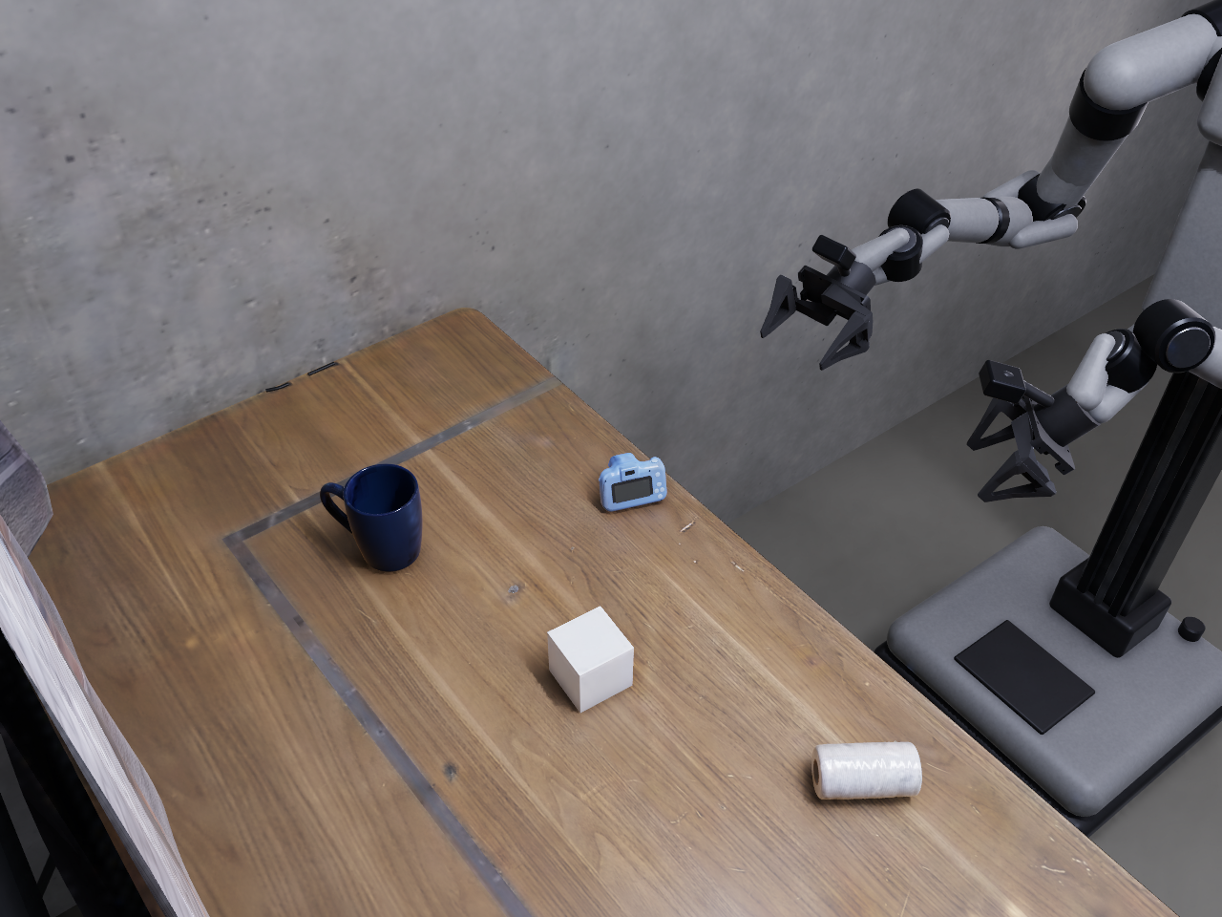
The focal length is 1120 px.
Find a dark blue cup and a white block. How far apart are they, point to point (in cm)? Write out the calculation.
Dark blue cup: at (390, 544), depth ≈ 124.9 cm
White block: at (591, 648), depth ≈ 113.8 cm
Difference in the image plane ≈ 24.5 cm
Depth difference = 124.9 - 113.8 = 11.1 cm
Total distance = √(difference in the image plane² + depth difference²) = √(24.5² + 11.1²) = 26.9 cm
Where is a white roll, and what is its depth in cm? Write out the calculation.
Pixel: (829, 764)
Edge pixels: (811, 772), (921, 768)
Apparent span = √((921 - 811)² + (772 - 768)²) = 110 px
True span ≈ 10.4 cm
Distance = focal length × true span / apparent span = 1120 × 10.4 / 110 = 105.9 cm
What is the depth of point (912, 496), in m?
2.613
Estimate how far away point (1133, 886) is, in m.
1.029
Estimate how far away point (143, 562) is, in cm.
130.3
